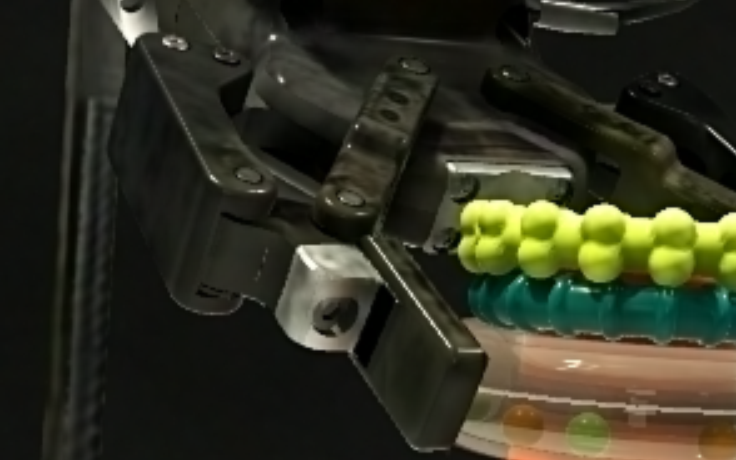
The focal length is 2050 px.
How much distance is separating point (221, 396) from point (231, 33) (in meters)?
1.14

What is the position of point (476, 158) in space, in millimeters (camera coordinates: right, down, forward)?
(22, -14, 411)

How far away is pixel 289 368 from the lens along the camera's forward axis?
1.56 metres

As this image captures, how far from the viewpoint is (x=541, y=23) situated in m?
0.52

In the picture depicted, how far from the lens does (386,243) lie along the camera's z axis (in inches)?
14.55

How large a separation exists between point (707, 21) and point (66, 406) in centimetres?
57.3

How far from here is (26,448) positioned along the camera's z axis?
5.089ft

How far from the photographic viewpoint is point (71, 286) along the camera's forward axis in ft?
5.17

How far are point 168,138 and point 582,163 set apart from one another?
0.304 feet

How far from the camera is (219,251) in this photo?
37.0 cm

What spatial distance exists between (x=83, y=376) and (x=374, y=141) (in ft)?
3.99

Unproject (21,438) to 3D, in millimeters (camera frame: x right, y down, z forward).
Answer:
(-261, 158, 1550)

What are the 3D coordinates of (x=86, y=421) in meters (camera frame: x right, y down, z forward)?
(-0.217, 0.147, 1.581)

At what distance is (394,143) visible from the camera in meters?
0.39

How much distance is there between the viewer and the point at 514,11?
47.0 centimetres

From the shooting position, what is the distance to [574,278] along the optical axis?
1.161ft
